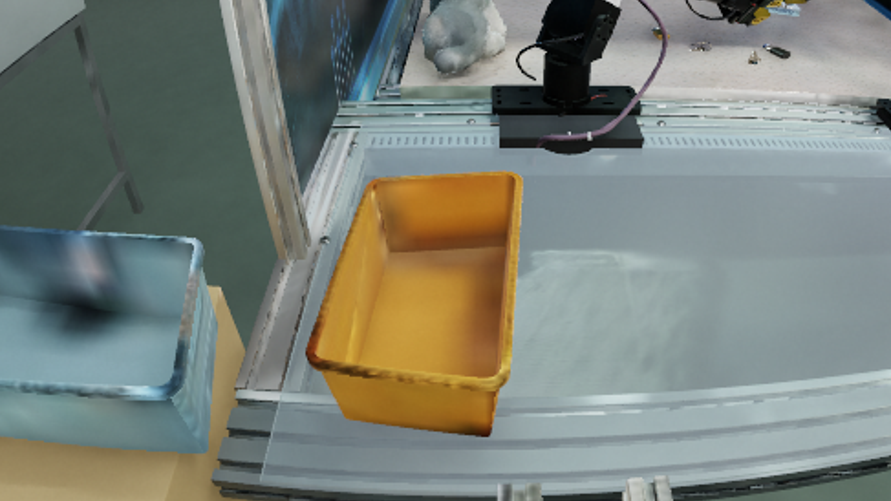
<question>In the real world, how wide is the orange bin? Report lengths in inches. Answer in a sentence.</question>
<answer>It measures about 5.6 in.</answer>
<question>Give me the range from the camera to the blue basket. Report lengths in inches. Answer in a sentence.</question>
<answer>I'd say 18.2 in.</answer>
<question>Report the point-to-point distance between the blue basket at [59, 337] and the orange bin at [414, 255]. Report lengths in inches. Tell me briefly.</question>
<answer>13.8 in or so.</answer>
